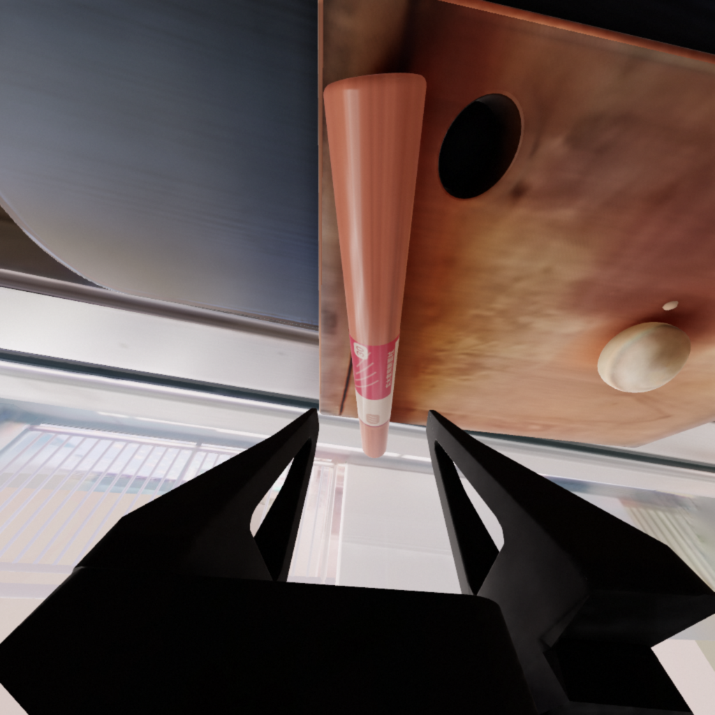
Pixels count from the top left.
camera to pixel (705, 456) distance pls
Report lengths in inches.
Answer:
13.1
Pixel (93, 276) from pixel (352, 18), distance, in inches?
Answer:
8.7
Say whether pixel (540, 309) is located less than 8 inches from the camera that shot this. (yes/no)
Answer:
Yes
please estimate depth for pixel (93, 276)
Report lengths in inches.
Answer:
6.3
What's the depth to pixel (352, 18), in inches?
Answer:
2.6
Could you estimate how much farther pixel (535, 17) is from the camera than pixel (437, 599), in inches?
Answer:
1.3
